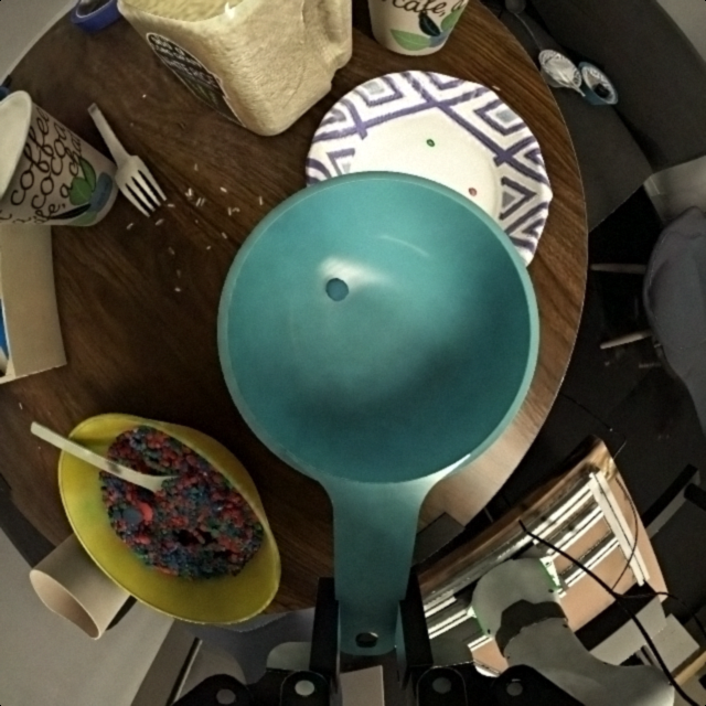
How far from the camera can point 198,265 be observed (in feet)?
0.71

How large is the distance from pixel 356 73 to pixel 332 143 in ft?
0.29

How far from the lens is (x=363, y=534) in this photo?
0.271ft

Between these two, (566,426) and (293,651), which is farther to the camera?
(566,426)

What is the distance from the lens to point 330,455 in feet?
0.30

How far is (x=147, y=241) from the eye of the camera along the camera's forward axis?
214 mm

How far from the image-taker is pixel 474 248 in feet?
0.30

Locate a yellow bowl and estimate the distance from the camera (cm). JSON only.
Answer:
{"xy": [231, 602], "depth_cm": 19.8}

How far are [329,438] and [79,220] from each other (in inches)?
9.89

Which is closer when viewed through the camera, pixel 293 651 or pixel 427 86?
pixel 293 651

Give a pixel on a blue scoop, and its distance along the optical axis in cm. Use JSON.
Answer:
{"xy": [430, 254], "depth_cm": 10.4}

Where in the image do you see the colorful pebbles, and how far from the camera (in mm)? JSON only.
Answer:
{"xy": [188, 499], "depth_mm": 206}

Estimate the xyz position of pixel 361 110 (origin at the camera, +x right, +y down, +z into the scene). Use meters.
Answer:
(0.005, -0.147, 0.173)

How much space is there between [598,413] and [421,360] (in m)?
1.70

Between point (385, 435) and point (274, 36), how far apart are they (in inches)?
7.14

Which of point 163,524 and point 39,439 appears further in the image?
point 39,439

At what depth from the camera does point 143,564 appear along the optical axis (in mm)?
211

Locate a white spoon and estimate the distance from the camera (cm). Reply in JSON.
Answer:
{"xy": [106, 466], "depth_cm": 17.8}

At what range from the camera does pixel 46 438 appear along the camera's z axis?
15.5 cm

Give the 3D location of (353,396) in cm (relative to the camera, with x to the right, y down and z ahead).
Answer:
(0.0, 1.4, 11.2)

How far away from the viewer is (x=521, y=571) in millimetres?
444
